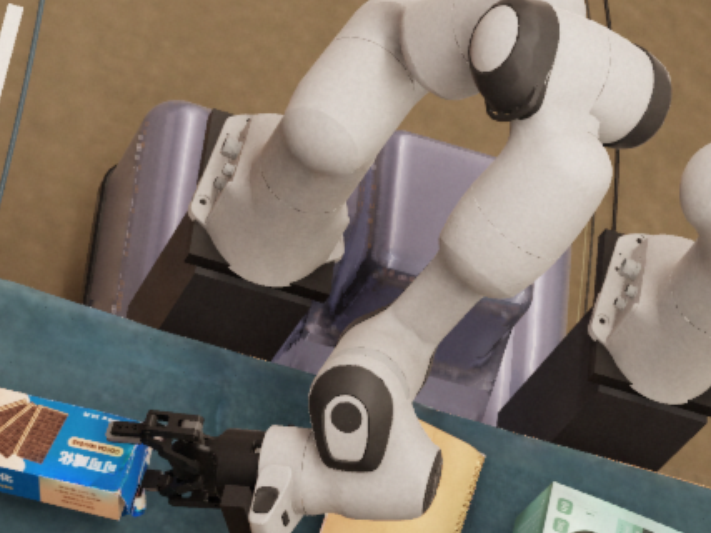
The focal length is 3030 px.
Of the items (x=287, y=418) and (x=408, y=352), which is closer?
(x=408, y=352)

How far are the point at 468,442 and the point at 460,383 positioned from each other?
0.768ft

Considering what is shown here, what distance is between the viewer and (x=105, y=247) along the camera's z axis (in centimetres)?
400.5

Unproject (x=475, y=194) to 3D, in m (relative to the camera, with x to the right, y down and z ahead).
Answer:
(0.115, -0.069, 2.911)

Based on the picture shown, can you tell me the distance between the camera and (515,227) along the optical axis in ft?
9.456

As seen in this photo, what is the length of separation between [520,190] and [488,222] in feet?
0.149

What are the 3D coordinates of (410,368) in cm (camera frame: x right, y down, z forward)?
(5.5, 10.3, 306.5)

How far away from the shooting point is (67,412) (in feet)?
10.420

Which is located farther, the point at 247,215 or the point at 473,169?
the point at 473,169

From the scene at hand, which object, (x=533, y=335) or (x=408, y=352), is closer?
(x=408, y=352)

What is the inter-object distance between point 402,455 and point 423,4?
1.507ft

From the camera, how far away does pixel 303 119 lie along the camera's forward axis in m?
3.113

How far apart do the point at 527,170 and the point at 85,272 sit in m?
1.298

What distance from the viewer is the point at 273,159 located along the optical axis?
10.834 feet

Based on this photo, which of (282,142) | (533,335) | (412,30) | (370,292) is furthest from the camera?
(533,335)

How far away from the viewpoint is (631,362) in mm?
3535

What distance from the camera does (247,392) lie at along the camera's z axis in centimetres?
337.4

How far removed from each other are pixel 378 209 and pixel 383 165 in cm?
6.1

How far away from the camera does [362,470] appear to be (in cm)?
302.6

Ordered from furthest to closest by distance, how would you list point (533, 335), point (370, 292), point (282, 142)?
point (533, 335) > point (370, 292) > point (282, 142)

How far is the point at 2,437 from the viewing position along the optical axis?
124.19 inches

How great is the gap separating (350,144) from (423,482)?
358 mm

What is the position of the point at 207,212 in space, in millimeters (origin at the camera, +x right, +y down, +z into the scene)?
(-168, -61, 3444)
